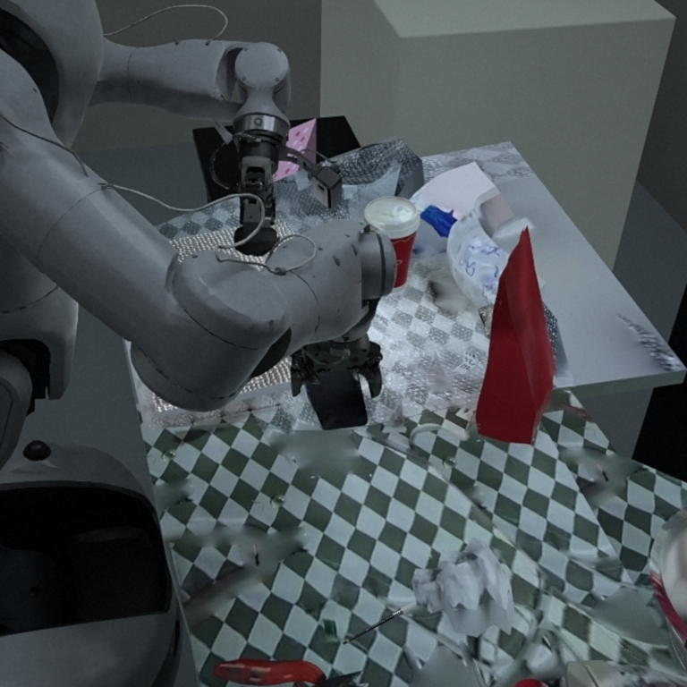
> How far off is the white crumpled tissue at [467, 589] from whoever took this picture? (in centimetres) A rough figure will do. Return JSON.
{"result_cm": 105}
> How far off is the red paper carrier bag at [511, 400] from whoever took this picture? (in centimetres) A rough figure will do. Return JSON.
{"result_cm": 123}
> How far off is the red handled pliers at [252, 670] from whoever took this picture? (in centimetres) A rough figure will do. Return JSON.
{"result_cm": 98}
> How far off is pixel [6, 191] from whoever took this picture? (in centimetres) A rough figure will do. Return JSON.
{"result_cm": 78}
> How far off is pixel [25, 559] from whoever took this picture? (in centimetres) A rough figure will do. Return JSON.
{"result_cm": 167}
